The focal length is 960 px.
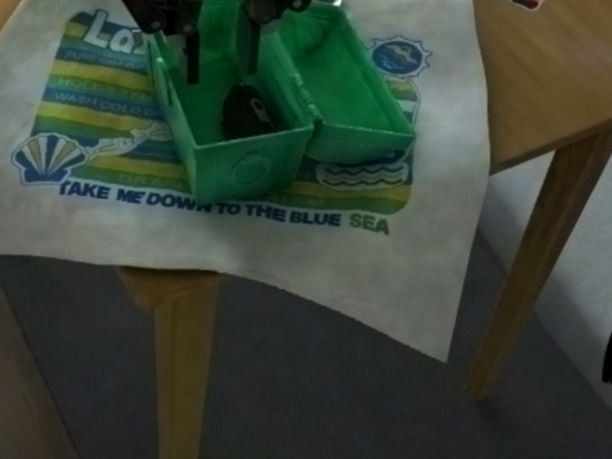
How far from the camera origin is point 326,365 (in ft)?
3.818

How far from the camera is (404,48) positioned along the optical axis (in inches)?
28.34

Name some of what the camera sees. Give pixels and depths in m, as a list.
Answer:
- tote bag [52,184]: 0.610 m

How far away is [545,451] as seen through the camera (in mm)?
1119

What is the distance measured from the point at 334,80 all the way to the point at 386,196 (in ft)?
0.369

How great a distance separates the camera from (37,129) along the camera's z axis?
2.089 feet

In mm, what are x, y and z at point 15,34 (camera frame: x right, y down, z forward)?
(-209, -140, 687)

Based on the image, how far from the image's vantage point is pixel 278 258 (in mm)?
589

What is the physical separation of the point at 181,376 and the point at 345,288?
0.648 ft

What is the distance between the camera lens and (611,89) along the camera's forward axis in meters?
0.729

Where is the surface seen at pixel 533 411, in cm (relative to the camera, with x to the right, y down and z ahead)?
(27.2, 21.9, 115.2)

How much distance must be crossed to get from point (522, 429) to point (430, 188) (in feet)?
1.948

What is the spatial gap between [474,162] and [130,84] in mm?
244

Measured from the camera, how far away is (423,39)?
2.370ft

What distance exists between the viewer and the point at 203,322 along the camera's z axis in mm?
688
